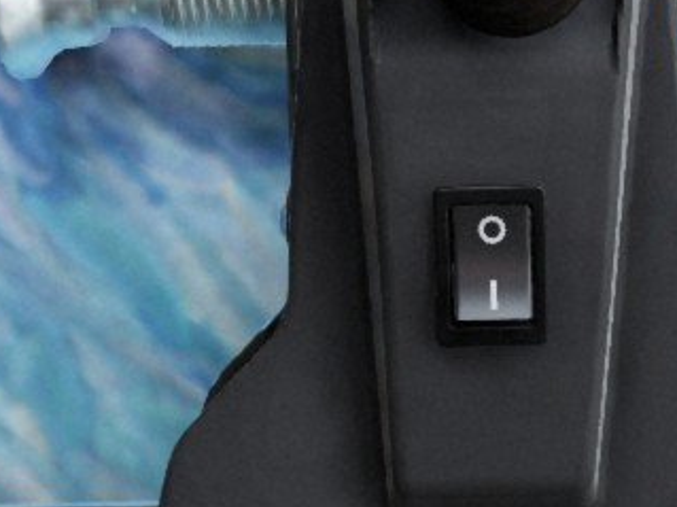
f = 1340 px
[request] From the camera's point of view, which is nearer: the spot at pixel <465, 85> or the spot at pixel <219, 145>?
[reply] the spot at pixel <465, 85>
[request] So how far away from us is the desk lamp at <491, 442> in this picture?
[reply] 17.2 cm
[request] Determine whether the spot at pixel <504, 92> is located at a distance greater than 30 cm from the camera. Write 1 for yes and 0 for no.
[reply] 0
[request] If you measured straight from the spot at pixel <618, 177> to the desk lamp at <491, 442> with a ruler, what would you get?
[reply] 3.8 cm
